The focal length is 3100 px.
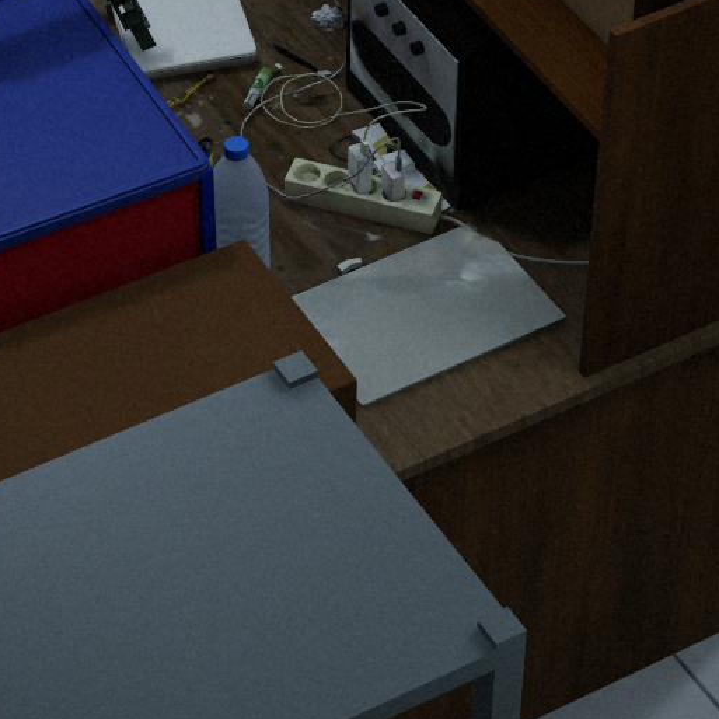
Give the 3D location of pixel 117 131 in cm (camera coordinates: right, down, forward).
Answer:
(-32.7, -30.8, 417.7)

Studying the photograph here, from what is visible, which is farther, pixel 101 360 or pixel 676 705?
pixel 676 705

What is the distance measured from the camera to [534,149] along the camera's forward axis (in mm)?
4582

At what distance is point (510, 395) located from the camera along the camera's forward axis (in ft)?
14.171

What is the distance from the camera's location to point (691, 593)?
4875 millimetres

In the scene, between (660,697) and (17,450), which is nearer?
(17,450)

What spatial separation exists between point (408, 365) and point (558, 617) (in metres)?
0.578

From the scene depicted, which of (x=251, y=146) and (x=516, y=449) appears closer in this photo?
(x=516, y=449)

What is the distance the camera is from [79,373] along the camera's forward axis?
13.233 feet

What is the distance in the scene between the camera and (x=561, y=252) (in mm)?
4521

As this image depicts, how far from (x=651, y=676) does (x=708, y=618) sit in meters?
0.130

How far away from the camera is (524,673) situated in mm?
4766

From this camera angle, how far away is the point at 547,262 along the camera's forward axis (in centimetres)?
450.1

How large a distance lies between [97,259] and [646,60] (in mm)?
782

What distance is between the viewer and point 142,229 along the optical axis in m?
4.158

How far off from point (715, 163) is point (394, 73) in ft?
2.011

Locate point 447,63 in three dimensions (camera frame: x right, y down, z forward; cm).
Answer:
(12.6, -42.1, 441.9)
